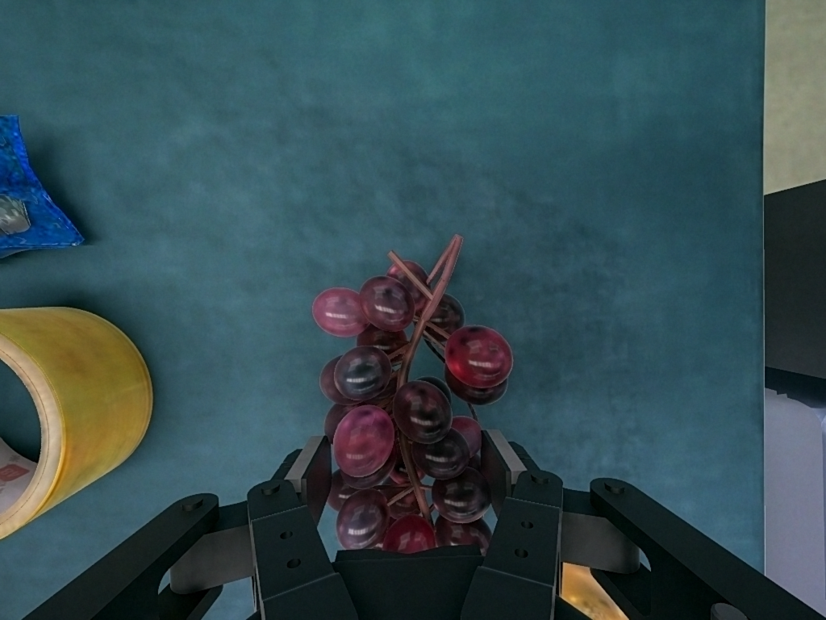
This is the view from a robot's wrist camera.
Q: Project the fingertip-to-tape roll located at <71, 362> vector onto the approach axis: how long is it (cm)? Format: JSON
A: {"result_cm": 1.0}
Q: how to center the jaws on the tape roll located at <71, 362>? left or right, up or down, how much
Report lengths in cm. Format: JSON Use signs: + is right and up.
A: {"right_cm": -13.6, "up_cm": 3.7}
